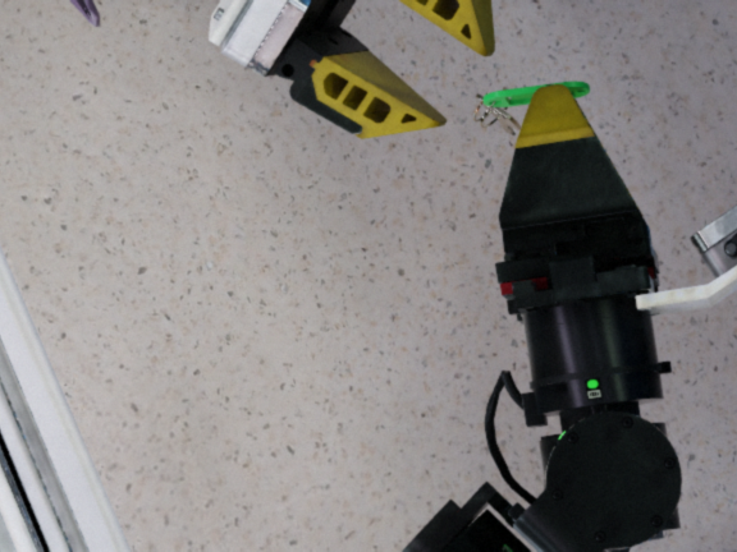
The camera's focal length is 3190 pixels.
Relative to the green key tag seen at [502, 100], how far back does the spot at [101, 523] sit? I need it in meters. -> approximately 0.26m
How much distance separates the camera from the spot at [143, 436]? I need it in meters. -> approximately 1.68m
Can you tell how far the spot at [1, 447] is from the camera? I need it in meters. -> approximately 1.77m
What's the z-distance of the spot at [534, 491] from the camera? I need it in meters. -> approximately 1.67m
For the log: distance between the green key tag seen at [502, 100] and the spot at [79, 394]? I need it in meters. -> approximately 0.36m
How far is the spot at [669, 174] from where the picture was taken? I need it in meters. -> approximately 1.69m
